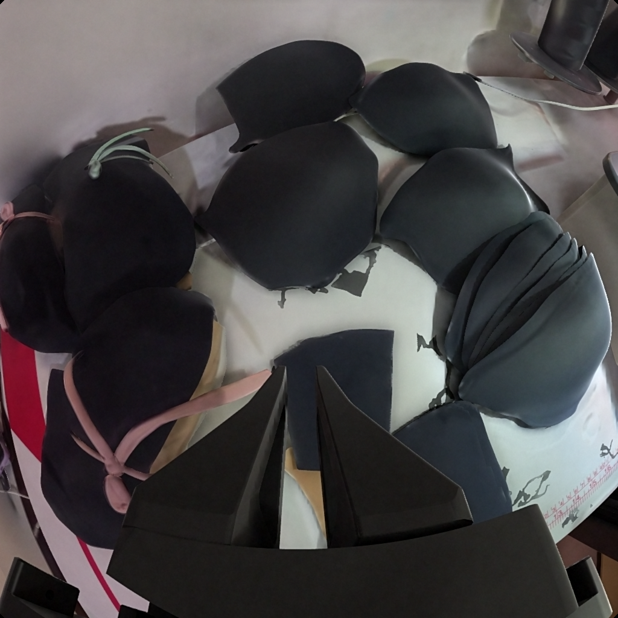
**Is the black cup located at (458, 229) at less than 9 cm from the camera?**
Nope

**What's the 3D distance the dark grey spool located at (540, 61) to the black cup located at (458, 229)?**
24.5 cm

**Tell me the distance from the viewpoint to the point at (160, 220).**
19.9 cm

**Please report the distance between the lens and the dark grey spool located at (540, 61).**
16.8 cm

